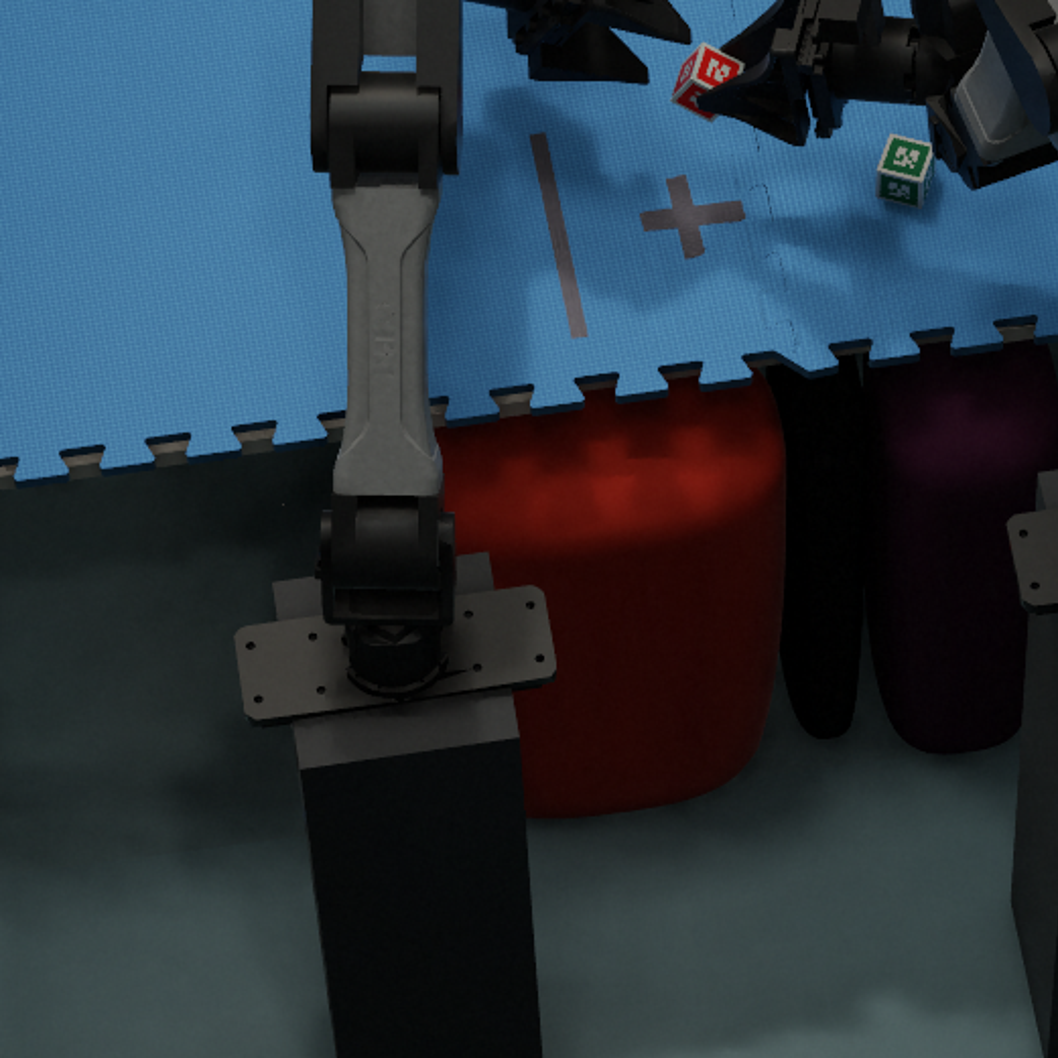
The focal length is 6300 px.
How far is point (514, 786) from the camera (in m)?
4.036
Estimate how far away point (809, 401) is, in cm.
431.8
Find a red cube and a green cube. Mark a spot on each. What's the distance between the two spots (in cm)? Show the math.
Red cube: pixel (705, 68), depth ≈ 418.8 cm
Green cube: pixel (910, 183), depth ≈ 427.1 cm
Difference in the image plane ≈ 15.6 cm
Depth difference = 427.1 - 418.8 = 8.3 cm
Distance = √(difference in the image plane² + depth difference²) = √(15.6² + 8.3²) = 17.7 cm
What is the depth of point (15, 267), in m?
4.269
